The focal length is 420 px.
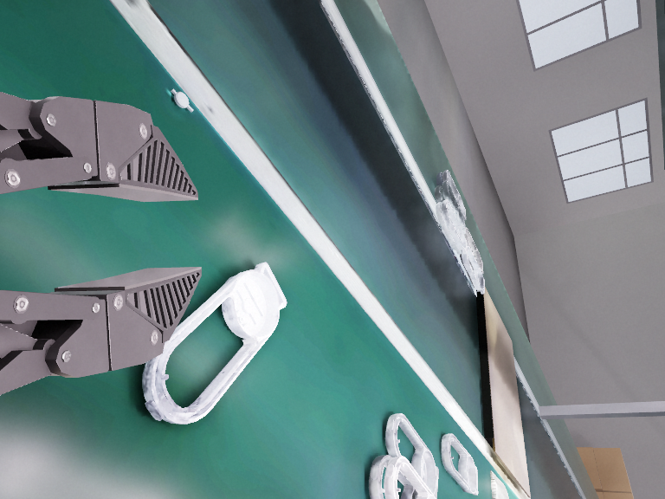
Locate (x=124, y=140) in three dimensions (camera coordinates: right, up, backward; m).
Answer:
(-0.070, 0.036, -0.139)

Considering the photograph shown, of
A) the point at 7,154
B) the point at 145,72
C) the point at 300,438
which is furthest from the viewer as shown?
the point at 300,438

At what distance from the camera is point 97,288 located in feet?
0.452

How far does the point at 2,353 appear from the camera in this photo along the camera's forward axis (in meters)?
0.097

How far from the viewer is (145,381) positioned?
279mm

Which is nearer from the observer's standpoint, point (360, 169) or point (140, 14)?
point (140, 14)

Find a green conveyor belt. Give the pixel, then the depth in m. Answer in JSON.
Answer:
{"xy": [249, 47], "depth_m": 0.503}

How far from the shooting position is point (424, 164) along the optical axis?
1.086 meters

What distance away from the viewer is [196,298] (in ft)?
1.127

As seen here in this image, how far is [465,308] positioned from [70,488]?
3.315 ft

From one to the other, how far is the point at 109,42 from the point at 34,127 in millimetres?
280

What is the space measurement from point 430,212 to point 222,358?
776mm

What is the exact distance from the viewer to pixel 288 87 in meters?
0.562

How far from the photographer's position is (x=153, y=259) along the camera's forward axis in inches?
12.46

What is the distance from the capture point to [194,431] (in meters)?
0.312

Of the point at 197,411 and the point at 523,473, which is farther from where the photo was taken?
the point at 523,473

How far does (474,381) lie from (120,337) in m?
1.021

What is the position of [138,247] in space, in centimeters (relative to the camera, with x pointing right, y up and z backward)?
(-14.4, 0.2, -30.8)
